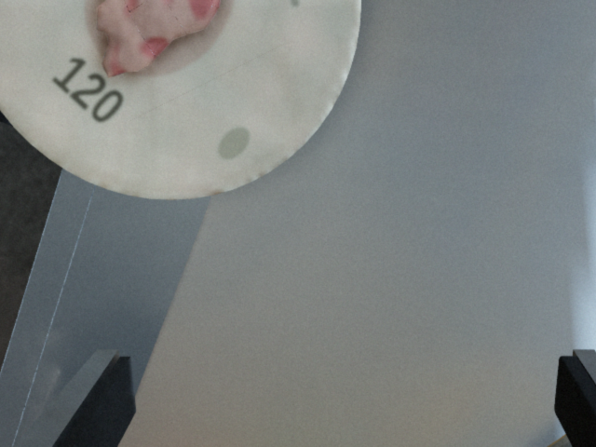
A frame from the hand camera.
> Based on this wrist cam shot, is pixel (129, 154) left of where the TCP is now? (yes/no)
Yes.
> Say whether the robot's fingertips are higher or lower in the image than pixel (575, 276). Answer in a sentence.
The robot's fingertips are lower in the image.
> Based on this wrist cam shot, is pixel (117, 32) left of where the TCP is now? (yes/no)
Yes.
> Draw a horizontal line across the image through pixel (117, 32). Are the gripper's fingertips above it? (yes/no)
No.
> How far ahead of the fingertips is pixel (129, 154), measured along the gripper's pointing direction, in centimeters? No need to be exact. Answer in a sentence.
Along where the gripper points, the separation between its tips and pixel (129, 154) is 5 cm.
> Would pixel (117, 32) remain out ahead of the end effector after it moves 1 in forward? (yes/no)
Yes.
